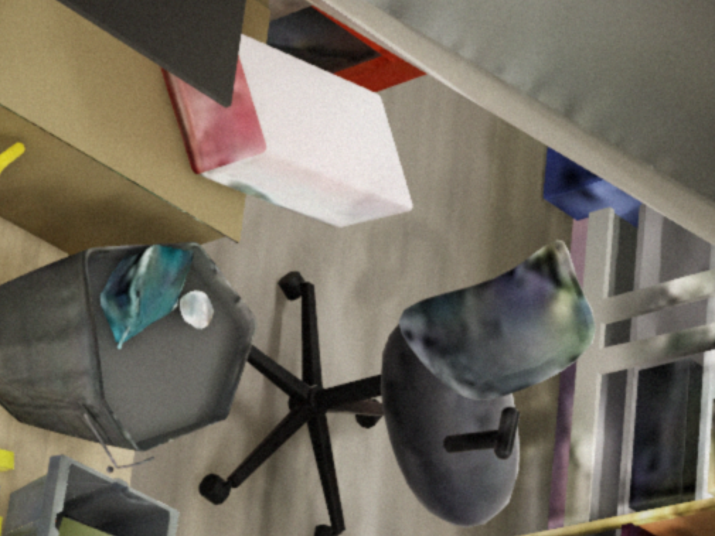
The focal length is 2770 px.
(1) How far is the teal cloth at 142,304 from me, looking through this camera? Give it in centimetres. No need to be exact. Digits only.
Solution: 445
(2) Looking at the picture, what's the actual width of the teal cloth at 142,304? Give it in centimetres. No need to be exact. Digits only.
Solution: 12
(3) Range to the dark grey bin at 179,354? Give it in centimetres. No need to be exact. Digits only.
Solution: 458
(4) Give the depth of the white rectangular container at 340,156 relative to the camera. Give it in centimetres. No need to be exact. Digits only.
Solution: 461
